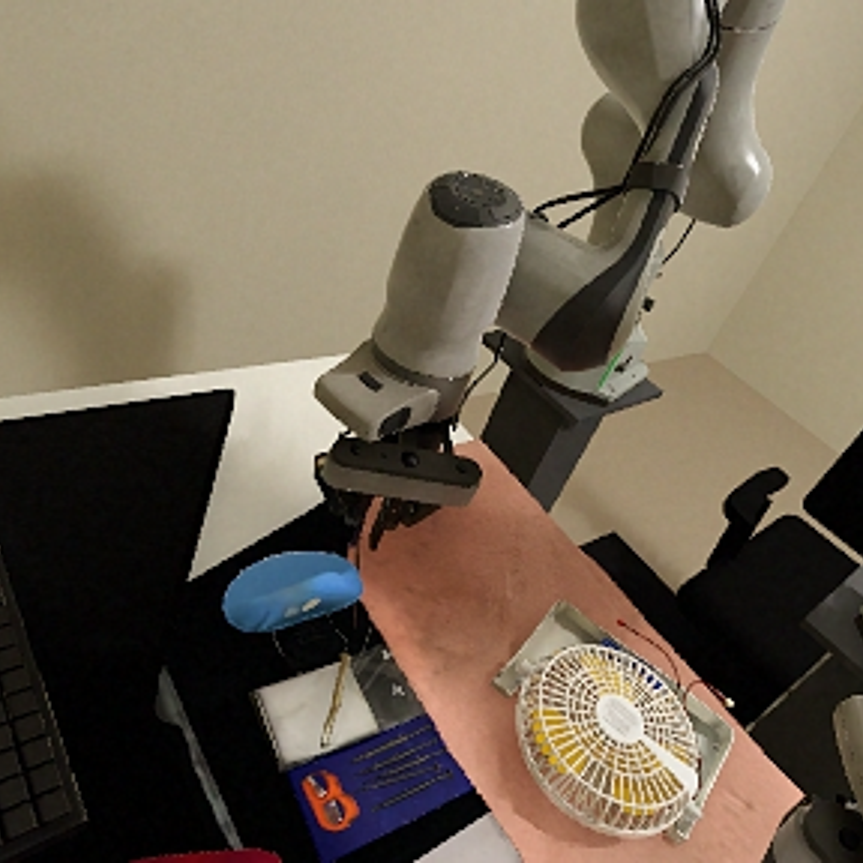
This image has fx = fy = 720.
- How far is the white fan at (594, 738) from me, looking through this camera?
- Approximately 58.0 cm.
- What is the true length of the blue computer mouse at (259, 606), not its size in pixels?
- Around 12.7 cm, longest side.
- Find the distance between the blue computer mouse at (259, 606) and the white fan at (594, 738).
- About 30.3 cm, straight-line.
